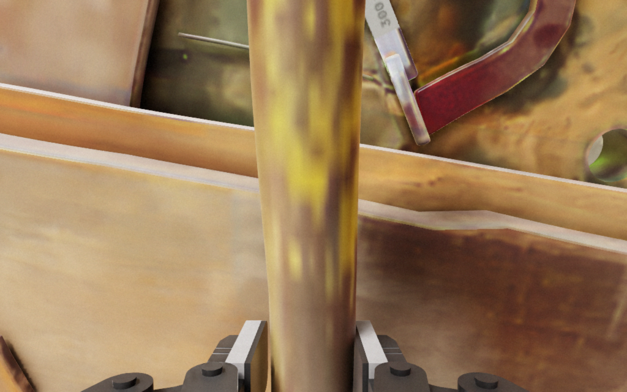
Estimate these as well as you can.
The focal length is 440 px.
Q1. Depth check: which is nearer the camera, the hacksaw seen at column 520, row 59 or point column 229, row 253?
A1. Point column 229, row 253.

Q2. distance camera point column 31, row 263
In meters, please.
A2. Approximately 0.178m.

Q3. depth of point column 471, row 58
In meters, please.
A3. 0.218m from the camera.

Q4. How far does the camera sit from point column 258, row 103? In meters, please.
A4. Somewhere near 0.108m.

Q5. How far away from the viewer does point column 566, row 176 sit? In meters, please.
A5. 0.234m or so.

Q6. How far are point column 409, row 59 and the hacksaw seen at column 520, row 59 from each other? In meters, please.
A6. approx 0.054m

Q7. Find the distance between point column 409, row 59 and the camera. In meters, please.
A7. 0.209m, roughly.

